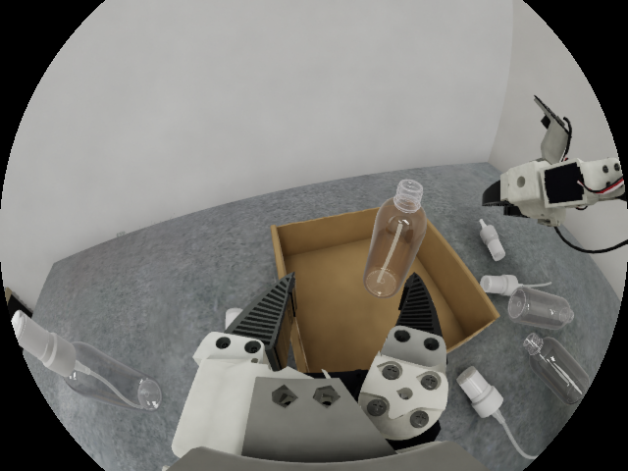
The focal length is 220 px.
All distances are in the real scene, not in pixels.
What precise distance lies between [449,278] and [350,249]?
0.108m

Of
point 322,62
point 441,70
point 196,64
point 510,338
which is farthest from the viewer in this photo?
point 441,70

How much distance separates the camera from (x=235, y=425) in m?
0.031

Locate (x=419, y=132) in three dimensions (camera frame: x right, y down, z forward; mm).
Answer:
(189, -183, 327)

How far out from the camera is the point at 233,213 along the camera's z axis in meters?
0.293

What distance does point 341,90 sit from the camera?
0.249m

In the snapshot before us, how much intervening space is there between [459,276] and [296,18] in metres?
0.328

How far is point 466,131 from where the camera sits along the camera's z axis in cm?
34.9

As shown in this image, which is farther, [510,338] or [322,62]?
[322,62]

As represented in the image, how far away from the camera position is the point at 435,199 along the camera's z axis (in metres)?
0.301

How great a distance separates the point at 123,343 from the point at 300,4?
43.4cm

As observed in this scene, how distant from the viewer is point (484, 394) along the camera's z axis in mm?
95

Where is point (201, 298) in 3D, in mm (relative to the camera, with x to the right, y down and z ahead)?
(-115, 65, 195)

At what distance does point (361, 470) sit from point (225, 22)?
319 millimetres

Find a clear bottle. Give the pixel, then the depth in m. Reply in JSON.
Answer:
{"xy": [130, 392], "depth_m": 0.083}

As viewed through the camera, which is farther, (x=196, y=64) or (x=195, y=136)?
(x=195, y=136)

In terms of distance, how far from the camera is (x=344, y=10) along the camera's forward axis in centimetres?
16.6

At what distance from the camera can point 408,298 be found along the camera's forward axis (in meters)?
0.084
